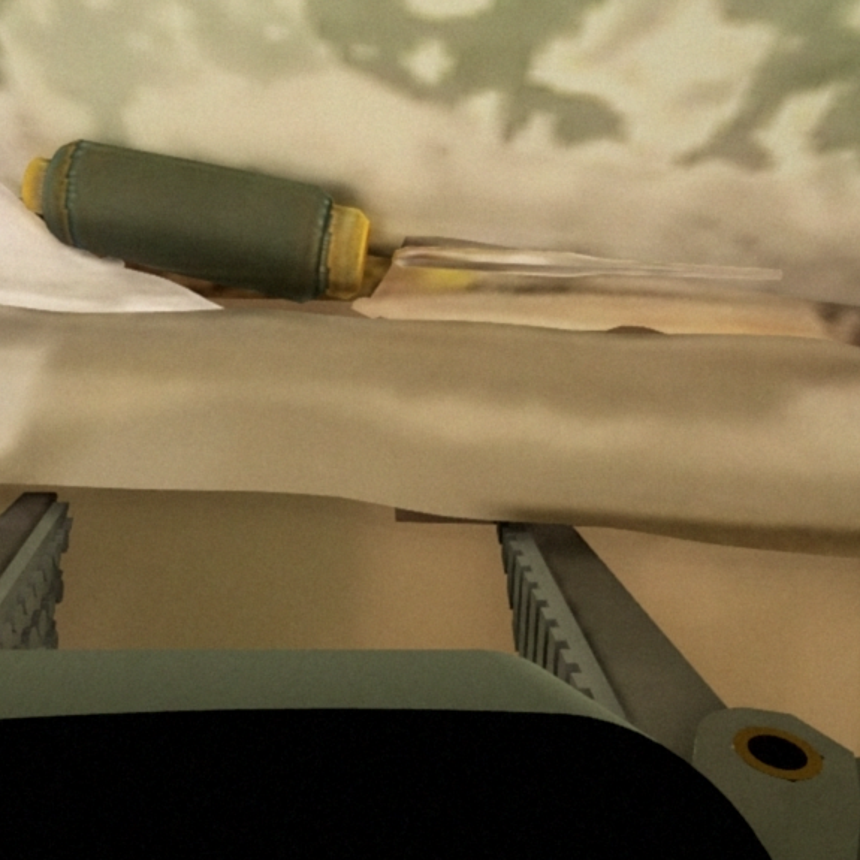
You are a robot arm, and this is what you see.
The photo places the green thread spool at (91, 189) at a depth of 15 cm.
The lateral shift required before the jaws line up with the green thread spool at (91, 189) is 3 cm to the left.
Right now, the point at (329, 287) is 5 cm from the gripper tips.
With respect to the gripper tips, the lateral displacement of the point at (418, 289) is 2 cm to the right.
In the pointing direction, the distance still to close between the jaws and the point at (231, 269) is 3 cm.
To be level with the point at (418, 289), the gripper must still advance 5 cm.
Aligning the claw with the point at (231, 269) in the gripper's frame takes 1 cm to the left and 4 cm up.
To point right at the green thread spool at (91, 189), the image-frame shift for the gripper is up.
